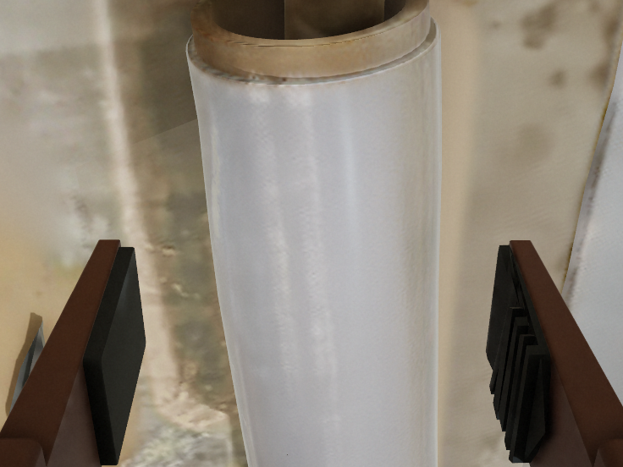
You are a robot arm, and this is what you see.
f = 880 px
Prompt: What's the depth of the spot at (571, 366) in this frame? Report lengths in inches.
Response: 5.7

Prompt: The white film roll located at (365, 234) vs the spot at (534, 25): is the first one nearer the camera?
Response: Yes.

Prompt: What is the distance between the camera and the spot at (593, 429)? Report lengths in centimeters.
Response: 13.2

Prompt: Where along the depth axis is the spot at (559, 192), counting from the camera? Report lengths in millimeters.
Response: 338

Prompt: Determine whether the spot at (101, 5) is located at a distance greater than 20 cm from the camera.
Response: Yes.

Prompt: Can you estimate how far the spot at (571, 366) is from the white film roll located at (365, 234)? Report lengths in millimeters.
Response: 122

